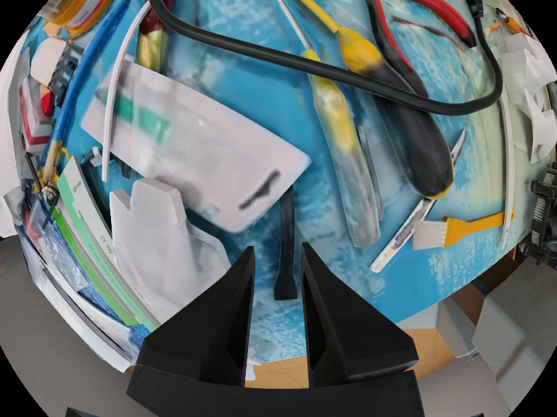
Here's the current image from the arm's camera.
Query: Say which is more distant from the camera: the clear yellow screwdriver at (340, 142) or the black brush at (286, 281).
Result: The black brush.
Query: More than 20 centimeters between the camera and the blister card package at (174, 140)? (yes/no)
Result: No.
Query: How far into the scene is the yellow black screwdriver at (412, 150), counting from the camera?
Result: Approximately 9 centimeters.
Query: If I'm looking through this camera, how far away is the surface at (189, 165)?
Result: Approximately 10 centimeters.
